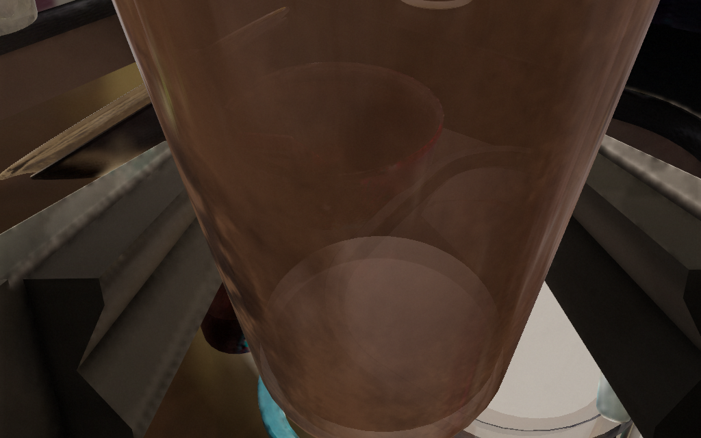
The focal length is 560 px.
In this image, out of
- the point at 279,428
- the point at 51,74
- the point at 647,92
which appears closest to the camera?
the point at 279,428

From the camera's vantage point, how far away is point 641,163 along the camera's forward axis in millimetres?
81

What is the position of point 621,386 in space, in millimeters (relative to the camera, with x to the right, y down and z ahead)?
(32, 20, 67)

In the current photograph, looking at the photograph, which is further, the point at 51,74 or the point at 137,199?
the point at 51,74

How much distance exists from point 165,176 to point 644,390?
70 millimetres

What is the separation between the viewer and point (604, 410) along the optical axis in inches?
8.31

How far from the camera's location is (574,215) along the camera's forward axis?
0.093 metres

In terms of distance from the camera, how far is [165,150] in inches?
3.82

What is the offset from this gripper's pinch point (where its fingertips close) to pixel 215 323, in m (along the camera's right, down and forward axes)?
(-0.065, 0.052, 0.134)

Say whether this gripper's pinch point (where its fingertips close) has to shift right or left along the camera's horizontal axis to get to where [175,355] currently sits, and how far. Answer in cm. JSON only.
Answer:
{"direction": "left", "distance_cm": 2.9}

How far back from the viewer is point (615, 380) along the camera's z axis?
6.8 cm

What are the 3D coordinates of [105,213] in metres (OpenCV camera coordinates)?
(-0.031, -0.001, 0.071)

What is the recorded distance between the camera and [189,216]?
0.290ft

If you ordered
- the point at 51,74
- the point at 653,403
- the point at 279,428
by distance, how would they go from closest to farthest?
the point at 653,403
the point at 279,428
the point at 51,74

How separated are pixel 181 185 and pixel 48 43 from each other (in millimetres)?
417

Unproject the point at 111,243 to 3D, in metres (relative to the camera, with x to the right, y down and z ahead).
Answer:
(-0.026, 0.003, 0.062)

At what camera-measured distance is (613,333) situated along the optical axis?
7.1cm

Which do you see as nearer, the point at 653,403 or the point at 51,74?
the point at 653,403

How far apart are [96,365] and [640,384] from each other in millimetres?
61

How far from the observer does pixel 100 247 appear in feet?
0.200

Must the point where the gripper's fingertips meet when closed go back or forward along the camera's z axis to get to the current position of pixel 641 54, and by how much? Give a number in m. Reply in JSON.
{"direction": "forward", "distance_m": 0.236}

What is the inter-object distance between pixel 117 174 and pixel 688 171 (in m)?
0.308

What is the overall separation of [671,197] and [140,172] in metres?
0.073

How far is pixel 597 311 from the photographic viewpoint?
0.250 ft

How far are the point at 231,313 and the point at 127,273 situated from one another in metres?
0.188

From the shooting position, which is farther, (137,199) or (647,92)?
(647,92)

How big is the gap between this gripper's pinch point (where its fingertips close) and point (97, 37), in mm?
423
